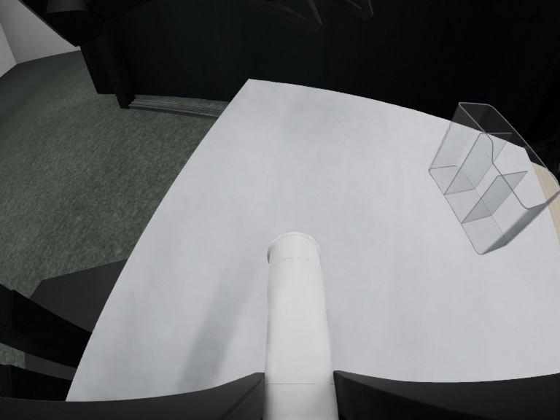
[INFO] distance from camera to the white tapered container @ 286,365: 6.7 centimeters
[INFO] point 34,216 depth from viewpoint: 100.0 centimeters
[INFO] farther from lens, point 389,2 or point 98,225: point 98,225
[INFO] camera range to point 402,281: 22.9 centimeters
